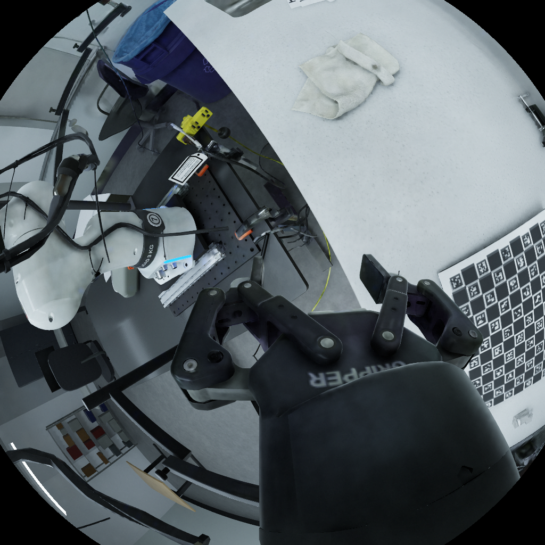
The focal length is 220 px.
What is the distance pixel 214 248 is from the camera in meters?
0.488

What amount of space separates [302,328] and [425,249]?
34.3cm

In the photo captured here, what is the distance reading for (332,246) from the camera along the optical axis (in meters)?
0.375

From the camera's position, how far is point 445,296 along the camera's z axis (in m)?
0.100

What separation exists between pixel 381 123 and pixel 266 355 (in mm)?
414

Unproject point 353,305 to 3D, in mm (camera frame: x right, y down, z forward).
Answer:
(470, 193, 1218)

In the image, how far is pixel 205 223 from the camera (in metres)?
0.512

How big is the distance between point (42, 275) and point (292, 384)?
12.52 inches

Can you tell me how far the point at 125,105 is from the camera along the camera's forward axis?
107.1 centimetres

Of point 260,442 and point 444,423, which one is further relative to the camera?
point 260,442

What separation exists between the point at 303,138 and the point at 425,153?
22.3 centimetres

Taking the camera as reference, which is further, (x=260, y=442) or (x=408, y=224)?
(x=408, y=224)

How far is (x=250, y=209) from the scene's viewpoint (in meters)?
0.475

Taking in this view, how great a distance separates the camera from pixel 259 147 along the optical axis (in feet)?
4.136

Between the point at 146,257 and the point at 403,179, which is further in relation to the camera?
the point at 146,257

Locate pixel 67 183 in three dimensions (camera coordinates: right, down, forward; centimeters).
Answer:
(-14.0, -6.1, 9.7)

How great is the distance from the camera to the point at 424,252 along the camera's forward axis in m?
0.314

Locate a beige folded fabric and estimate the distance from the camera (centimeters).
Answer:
[346,90], 29.1 centimeters
